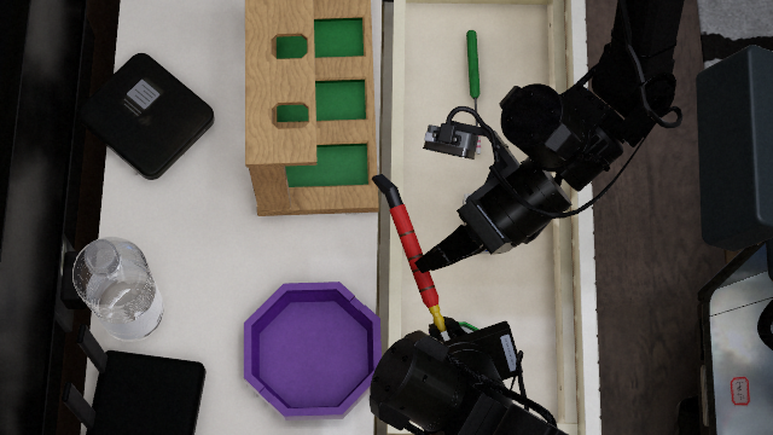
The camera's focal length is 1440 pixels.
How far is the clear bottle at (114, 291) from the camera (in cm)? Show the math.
Physical size ≈ 6.6 cm
Endpoints: (88, 305), (150, 274)
Apparent size = sqrt((150 - 88)^2 + (305 - 274)^2) = 69 px
Distance from the camera = focal length * physical size / apparent size = 1440 * 6.6 / 69 = 137.7 cm
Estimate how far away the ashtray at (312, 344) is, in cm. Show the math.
Physical size ≈ 14.1 cm
Endpoints: (312, 282), (312, 420)
Apparent size = 420 - 282 = 138 px
Distance from the camera = focal length * physical size / apparent size = 1440 * 14.1 / 138 = 147.1 cm
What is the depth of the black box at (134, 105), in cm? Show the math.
Physical size ≈ 12.1 cm
Endpoints: (106, 81), (187, 150)
Apparent size = sqrt((187 - 106)^2 + (150 - 81)^2) = 106 px
Distance from the camera = focal length * physical size / apparent size = 1440 * 12.1 / 106 = 164.4 cm
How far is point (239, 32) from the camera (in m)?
1.602
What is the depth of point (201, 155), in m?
1.549
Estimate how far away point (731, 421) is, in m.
1.613
